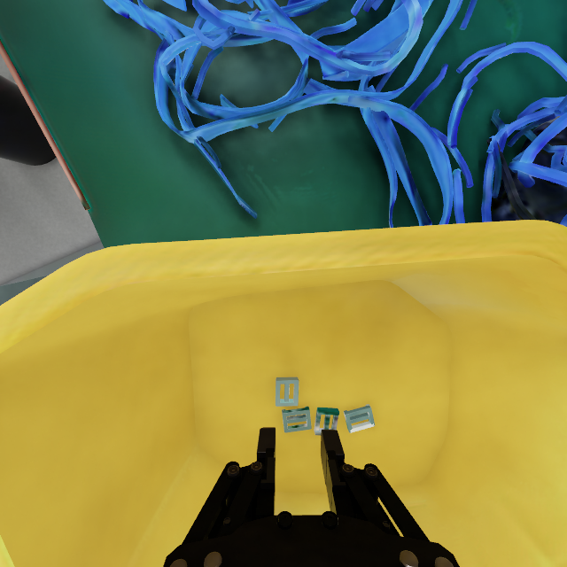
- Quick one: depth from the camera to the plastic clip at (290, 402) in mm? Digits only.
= 214
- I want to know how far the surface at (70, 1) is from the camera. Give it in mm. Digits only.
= 179
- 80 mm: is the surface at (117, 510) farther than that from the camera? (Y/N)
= Y
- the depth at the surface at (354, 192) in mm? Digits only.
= 210
